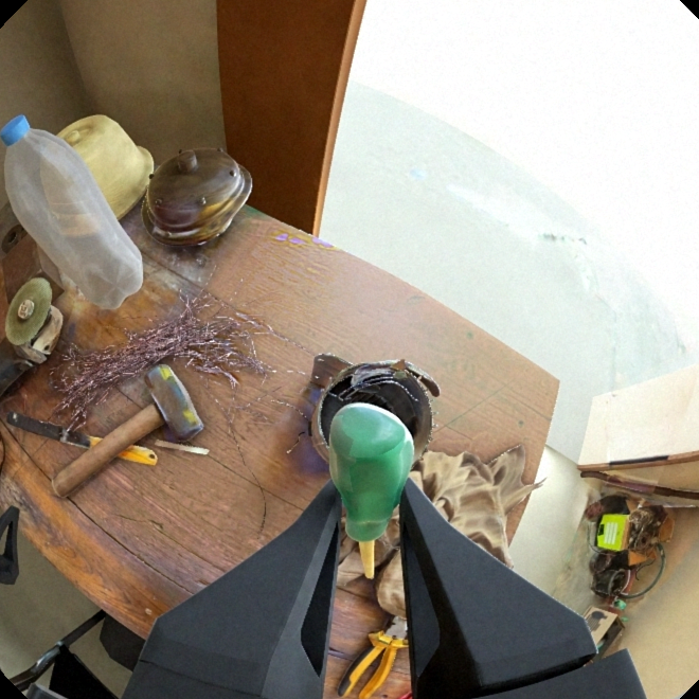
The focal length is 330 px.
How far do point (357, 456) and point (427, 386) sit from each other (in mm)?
294

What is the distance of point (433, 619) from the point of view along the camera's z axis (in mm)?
67

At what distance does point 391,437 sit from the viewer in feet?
0.204

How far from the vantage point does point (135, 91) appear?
67.0 cm

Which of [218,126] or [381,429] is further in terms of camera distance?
[218,126]

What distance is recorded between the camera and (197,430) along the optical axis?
0.378 m

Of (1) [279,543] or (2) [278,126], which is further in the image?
(2) [278,126]

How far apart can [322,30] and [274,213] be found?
57.1 centimetres

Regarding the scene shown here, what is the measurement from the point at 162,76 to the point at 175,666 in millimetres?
1111

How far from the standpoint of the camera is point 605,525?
116.1 cm

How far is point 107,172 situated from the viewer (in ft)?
1.284

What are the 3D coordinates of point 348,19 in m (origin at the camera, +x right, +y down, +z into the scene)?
(-0.003, -0.513, 0.328)

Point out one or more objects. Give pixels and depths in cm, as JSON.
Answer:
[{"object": "screwdriver", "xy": [375, 470], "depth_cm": 6.5}, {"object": "hammer", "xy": [172, 396], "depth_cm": 37.0}, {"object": "clear water bottle", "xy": [64, 182], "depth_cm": 21.2}]

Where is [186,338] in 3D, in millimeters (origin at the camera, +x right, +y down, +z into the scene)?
(-227, -15, 422)

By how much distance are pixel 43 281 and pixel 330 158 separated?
2.038 ft

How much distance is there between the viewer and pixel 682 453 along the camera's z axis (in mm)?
748

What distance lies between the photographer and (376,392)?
0.341 m

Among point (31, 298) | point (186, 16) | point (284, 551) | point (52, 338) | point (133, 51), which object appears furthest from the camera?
point (133, 51)
